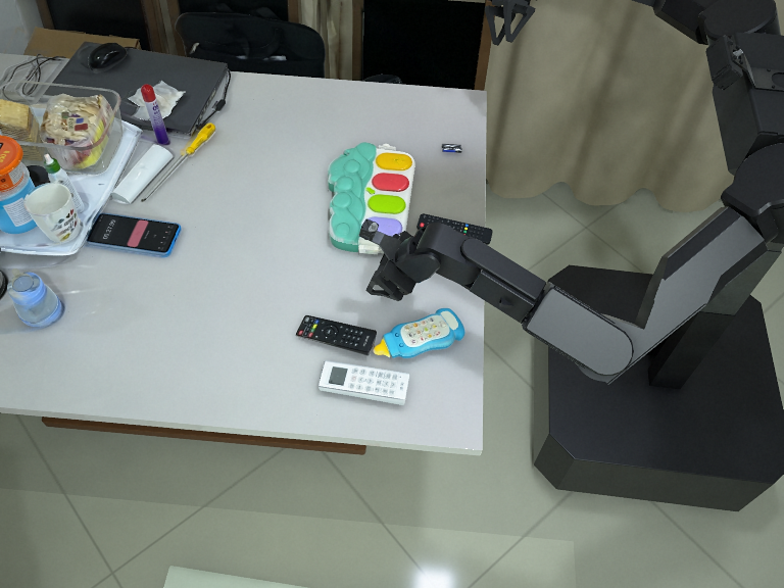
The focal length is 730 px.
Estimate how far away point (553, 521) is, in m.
1.95
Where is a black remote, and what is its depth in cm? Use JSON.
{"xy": [346, 332], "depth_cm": 132.3}
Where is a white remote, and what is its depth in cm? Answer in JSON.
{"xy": [387, 381], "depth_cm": 125.9}
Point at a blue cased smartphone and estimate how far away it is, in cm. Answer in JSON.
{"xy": [145, 237], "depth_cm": 144.8}
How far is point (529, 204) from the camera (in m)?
2.60
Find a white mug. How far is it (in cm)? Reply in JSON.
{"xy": [61, 216], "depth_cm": 138.1}
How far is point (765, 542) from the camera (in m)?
1.93
